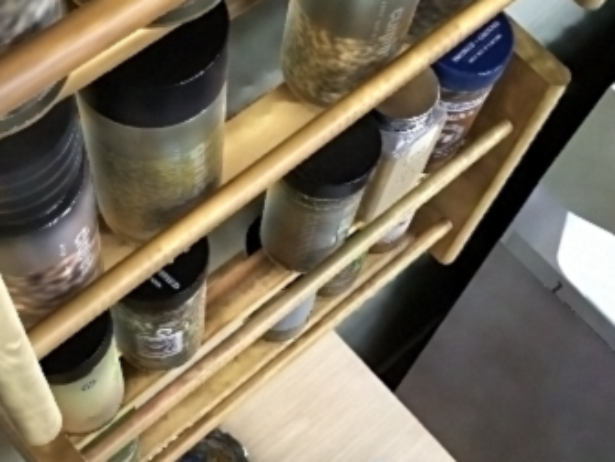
Distance, pixel (316, 0) to pixel (254, 453), in inches?
about 21.9 inches
What distance separates pixel (46, 375) from the camera, in inches?
about 15.1 inches
Tell me whether pixel (181, 41) is closer to the camera than pixel (316, 0). (Y/N)
Y
